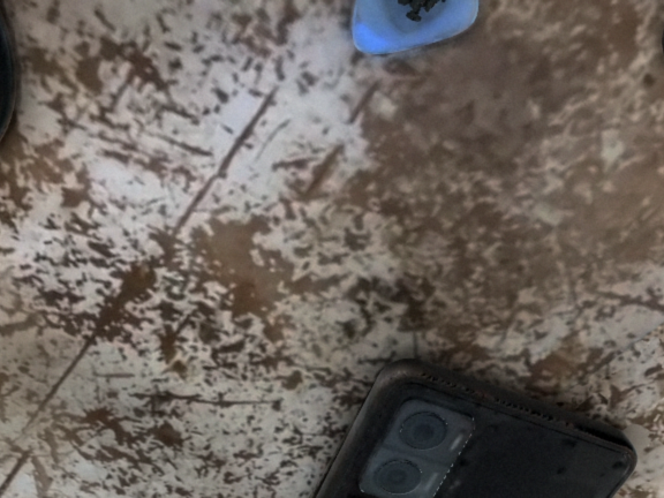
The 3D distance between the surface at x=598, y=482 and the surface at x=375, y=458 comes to 6cm.
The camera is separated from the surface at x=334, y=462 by 13cm.
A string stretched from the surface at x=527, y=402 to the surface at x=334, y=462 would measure 5cm.
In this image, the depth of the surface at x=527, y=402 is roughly 12cm.
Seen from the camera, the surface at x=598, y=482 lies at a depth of 13cm.
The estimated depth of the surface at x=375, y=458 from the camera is 12cm.
